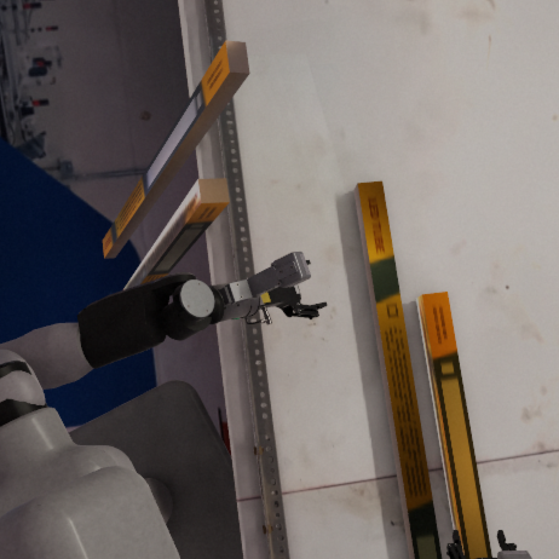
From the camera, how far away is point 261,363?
4.671 feet

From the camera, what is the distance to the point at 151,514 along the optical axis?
2.547 ft

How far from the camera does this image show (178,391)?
1.925 metres

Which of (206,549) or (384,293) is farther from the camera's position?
(206,549)

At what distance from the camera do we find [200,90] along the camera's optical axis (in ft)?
4.401

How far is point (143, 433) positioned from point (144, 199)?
567mm

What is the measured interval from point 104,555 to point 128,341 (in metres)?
0.479

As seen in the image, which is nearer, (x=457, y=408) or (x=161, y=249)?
(x=457, y=408)

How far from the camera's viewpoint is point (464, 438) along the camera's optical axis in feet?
4.539

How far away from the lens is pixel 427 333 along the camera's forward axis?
1.422 meters

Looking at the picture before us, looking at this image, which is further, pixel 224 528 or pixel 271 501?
pixel 224 528

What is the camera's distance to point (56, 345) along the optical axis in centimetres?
118.7

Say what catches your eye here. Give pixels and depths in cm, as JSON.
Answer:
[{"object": "slotted metal rail", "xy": [260, 436], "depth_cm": 139.5}, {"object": "tube light box", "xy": [380, 253], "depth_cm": 144.3}]

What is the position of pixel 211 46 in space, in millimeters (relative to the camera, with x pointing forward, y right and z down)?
(1540, -132, -452)

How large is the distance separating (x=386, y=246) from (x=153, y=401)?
775 millimetres

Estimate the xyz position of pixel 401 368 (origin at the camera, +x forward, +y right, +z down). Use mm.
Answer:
(1403, 220, 161)

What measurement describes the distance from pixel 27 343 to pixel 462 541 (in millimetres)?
801

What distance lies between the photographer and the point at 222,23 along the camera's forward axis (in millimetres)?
1552
